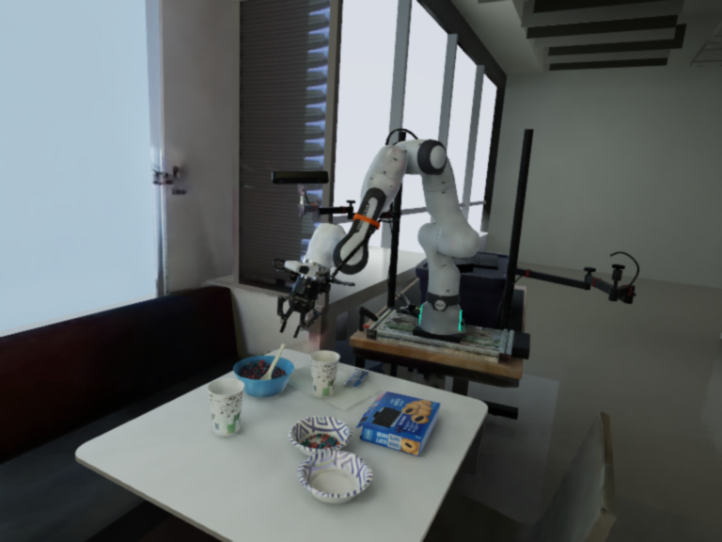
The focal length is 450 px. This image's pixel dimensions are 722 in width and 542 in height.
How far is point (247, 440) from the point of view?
106.0 centimetres

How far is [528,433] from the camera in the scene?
2.57 m

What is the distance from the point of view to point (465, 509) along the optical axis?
1.32 meters

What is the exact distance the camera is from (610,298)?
1191 mm

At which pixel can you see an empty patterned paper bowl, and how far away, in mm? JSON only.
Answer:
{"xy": [330, 480], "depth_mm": 935}

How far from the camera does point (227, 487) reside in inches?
35.39

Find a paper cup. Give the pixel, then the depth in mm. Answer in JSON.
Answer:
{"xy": [228, 406], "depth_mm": 1051}

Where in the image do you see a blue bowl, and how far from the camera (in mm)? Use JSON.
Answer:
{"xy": [251, 387], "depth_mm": 1245}

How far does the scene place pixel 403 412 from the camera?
1.14 meters

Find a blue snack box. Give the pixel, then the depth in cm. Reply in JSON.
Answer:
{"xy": [383, 422], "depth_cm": 109.1}

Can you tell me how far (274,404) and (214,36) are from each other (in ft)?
5.58

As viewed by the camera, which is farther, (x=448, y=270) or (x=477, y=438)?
(x=477, y=438)

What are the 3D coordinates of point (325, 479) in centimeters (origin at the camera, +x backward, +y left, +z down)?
(-93.7, 7.4, 43.6)

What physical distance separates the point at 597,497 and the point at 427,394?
1.819ft

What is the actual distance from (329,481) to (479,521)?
0.60 metres

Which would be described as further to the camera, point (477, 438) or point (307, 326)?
point (477, 438)

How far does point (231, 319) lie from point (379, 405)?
1.16 meters

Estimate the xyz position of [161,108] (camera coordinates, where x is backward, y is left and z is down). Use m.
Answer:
(-1.866, 0.832, -0.675)

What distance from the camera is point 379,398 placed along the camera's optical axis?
1.22m

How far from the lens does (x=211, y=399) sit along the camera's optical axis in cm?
105.2
